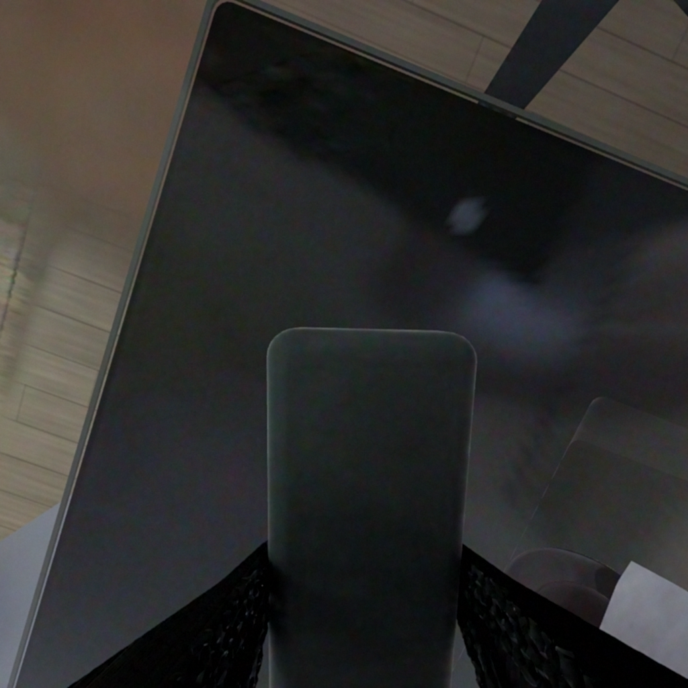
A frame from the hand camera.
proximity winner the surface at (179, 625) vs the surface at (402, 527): the surface at (179, 625)
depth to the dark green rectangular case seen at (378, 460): 7.4 cm
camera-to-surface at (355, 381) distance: 7.2 cm
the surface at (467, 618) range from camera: 7.8 cm
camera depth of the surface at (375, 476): 7.5 cm
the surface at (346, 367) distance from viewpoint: 7.1 cm
